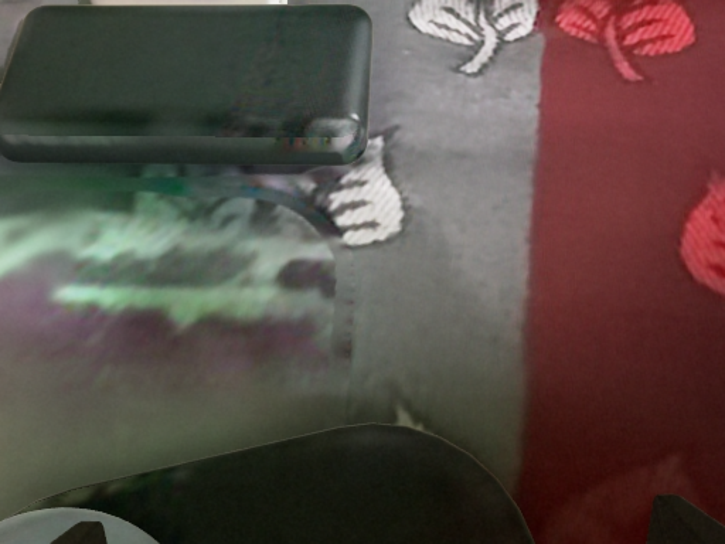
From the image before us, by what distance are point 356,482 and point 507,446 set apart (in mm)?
56

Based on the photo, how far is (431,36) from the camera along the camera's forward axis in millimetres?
322

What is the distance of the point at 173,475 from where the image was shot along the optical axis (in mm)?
198

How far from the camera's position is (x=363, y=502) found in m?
0.193

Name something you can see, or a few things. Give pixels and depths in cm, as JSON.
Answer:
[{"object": "black power bank", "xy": [111, 81], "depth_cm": 28.8}]

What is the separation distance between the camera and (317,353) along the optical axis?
0.242m

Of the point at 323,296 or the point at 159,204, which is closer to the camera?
the point at 323,296

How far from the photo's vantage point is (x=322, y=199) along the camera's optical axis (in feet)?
0.913

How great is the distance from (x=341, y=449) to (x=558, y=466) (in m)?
0.066

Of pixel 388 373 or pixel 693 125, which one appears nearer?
pixel 388 373

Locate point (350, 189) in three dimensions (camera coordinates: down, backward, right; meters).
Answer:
(-0.027, -0.282, -0.004)

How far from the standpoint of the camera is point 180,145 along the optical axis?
278 millimetres

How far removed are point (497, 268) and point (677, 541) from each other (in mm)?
168

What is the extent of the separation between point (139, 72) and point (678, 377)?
0.198 meters

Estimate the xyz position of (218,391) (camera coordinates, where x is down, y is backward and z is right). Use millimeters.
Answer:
(34, -238, -40)

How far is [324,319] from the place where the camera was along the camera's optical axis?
24.7 centimetres

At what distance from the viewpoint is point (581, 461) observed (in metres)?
0.230

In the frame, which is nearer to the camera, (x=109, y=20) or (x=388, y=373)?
(x=388, y=373)
